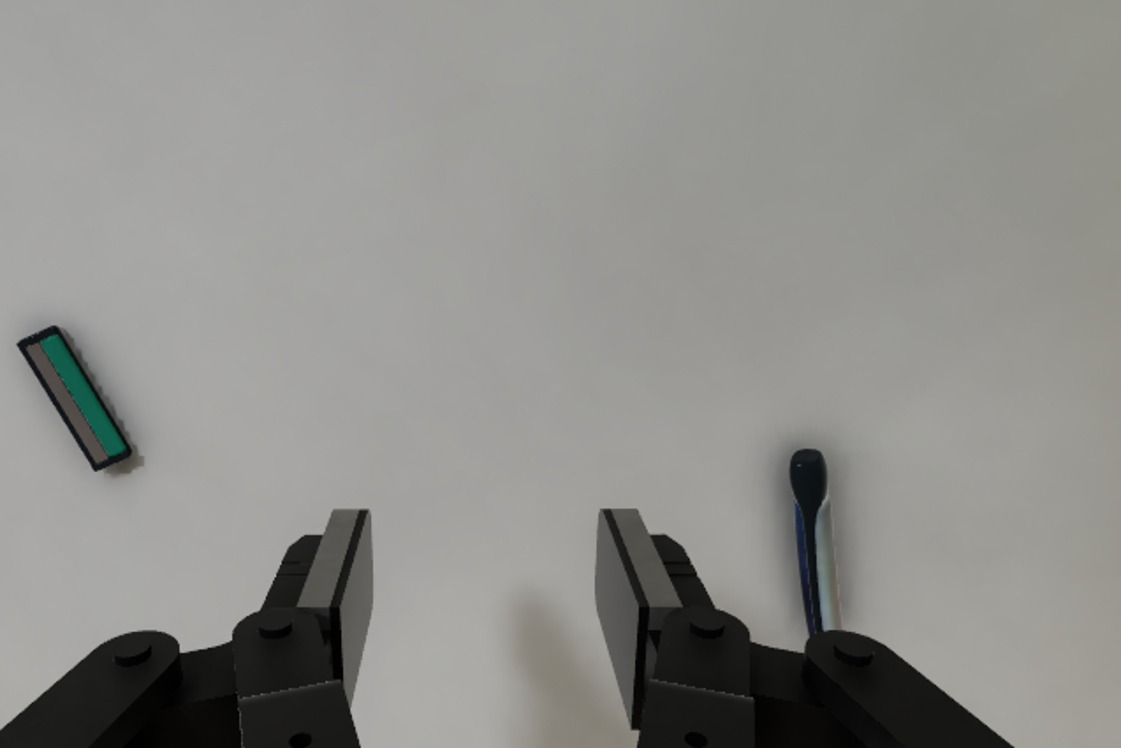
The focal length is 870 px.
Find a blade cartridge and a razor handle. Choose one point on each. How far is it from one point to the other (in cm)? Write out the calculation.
Blade cartridge: at (81, 396), depth ≈ 22.1 cm
Razor handle: at (822, 548), depth ≈ 23.2 cm
Difference across the image ≈ 19.8 cm
Depth difference = 23.2 - 22.1 = 1.1 cm
Straight-line distance = sqrt(difference across the image^2 + depth difference^2) = sqrt(19.8^2 + 1.1^2) = 19.8 cm
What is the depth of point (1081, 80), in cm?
20.9
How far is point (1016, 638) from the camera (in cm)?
25.5
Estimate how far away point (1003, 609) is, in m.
0.252
